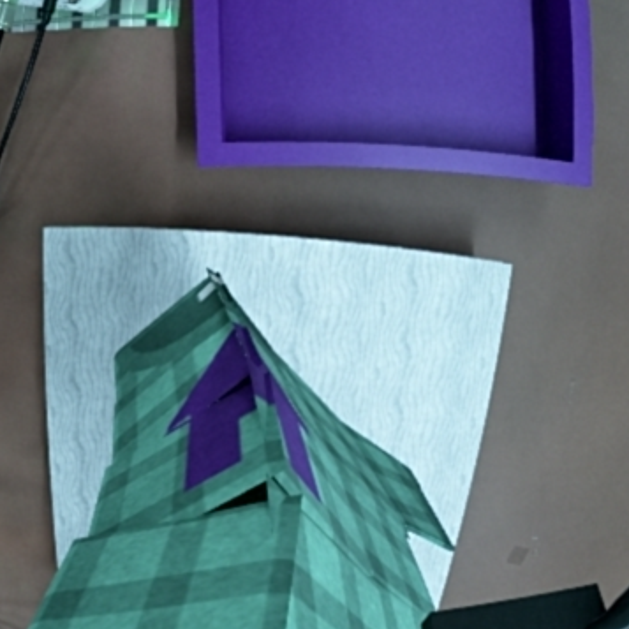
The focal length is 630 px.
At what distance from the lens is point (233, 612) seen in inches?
6.15

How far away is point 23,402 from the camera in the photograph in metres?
0.659

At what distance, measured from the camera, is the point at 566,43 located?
0.580 metres

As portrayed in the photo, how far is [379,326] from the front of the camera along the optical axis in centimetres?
60.1

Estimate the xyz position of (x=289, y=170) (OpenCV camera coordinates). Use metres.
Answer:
(-0.023, -0.149, 0.645)

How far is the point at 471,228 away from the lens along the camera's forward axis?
67.0 cm

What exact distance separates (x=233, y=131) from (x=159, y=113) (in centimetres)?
7.8

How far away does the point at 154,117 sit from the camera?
2.042 ft

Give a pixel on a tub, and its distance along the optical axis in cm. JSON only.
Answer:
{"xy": [312, 60], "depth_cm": 62.0}

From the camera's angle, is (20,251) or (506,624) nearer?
(506,624)

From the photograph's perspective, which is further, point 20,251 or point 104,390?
point 20,251

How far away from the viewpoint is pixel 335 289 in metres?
0.590

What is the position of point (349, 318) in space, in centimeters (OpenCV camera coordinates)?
(3.3, 0.3, 59.6)

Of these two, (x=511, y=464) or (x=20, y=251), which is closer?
(x=20, y=251)

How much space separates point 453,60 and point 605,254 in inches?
10.68

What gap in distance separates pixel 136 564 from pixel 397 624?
0.406 feet

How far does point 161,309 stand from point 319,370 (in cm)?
16.1

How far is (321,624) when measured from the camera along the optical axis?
177mm
